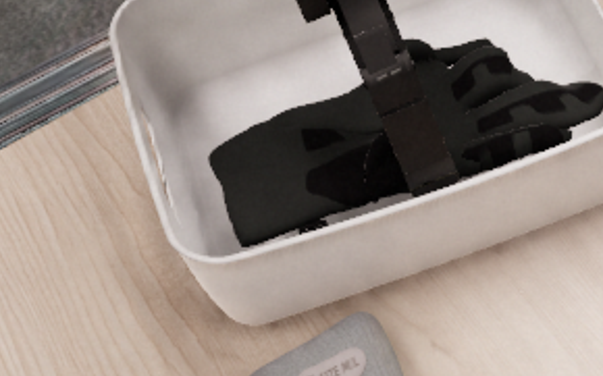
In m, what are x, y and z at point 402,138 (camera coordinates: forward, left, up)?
(0.627, -0.049, 0.024)

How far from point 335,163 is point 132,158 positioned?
0.582 ft

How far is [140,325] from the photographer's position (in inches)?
29.46

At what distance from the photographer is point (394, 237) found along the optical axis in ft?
2.203

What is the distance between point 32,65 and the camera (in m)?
1.746

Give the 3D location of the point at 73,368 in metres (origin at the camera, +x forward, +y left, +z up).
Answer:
(0.742, 0.129, -0.103)

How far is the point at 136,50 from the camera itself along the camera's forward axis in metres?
0.779

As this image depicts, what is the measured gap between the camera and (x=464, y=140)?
2.235ft

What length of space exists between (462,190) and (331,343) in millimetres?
110

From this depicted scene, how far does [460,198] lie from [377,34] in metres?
0.101

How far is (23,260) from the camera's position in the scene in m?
0.790

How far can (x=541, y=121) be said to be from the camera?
68.0 cm

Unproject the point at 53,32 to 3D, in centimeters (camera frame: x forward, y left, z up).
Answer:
(177.1, 33.0, 20.8)

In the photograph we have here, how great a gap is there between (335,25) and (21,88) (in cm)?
95.9

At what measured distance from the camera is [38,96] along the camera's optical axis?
1.686 m

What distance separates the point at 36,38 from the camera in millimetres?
1771
